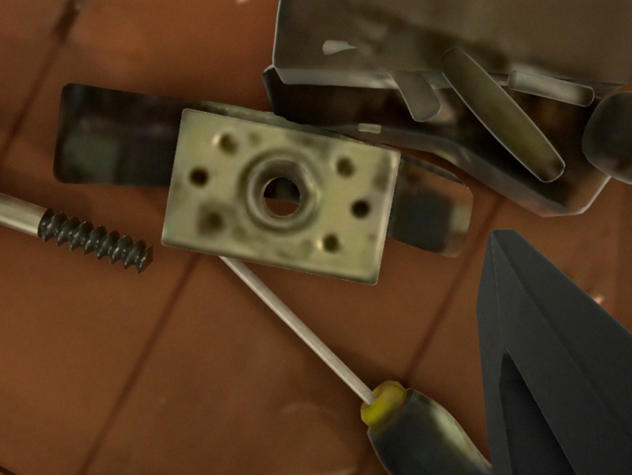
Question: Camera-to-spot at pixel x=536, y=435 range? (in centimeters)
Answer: around 8.4cm

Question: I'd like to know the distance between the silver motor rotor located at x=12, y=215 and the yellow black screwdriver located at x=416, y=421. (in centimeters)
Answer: around 10.6cm

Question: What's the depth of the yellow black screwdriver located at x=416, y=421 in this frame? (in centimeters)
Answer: around 18.2cm

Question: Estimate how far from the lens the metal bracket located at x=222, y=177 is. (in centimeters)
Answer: around 16.0cm

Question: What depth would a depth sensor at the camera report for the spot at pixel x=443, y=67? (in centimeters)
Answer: around 13.9cm

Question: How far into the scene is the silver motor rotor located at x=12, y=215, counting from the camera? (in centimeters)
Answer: around 18.0cm

